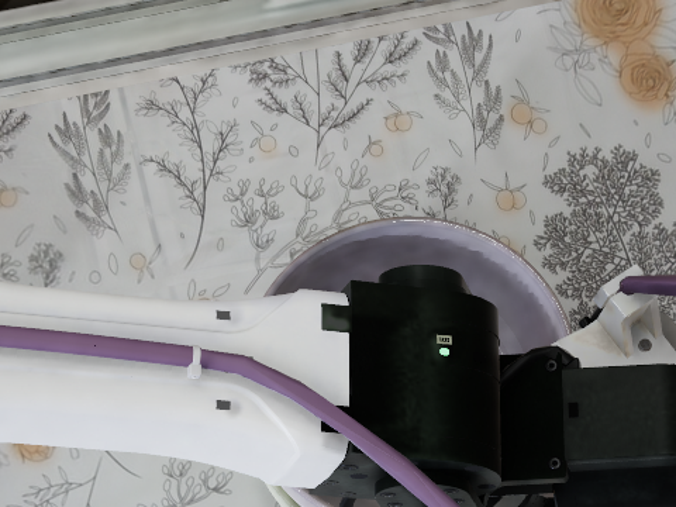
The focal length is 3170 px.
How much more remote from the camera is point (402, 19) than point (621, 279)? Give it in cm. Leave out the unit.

39

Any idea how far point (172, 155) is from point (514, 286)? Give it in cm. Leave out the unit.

21

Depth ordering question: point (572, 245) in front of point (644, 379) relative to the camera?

nope

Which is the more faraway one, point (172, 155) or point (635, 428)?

point (172, 155)

